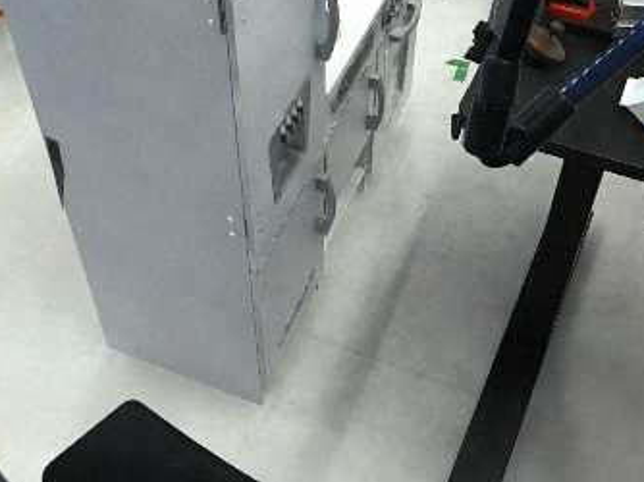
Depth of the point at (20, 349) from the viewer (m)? 1.48
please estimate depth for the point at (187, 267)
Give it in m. 1.20
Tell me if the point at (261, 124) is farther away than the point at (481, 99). yes
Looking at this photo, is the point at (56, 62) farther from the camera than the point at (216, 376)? no
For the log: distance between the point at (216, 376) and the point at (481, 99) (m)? 0.94
